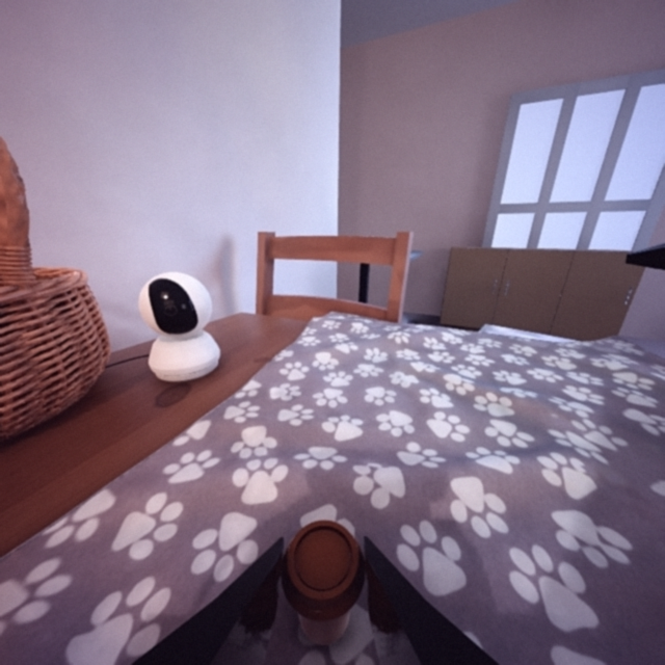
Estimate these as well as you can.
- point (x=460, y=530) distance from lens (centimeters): 13.9
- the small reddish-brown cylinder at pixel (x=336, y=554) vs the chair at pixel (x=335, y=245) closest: small reddish-brown cylinder
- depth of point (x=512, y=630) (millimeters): 104
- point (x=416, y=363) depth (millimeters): 311
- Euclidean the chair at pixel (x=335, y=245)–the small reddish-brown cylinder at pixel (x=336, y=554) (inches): 20.3
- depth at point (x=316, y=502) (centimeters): 15.0
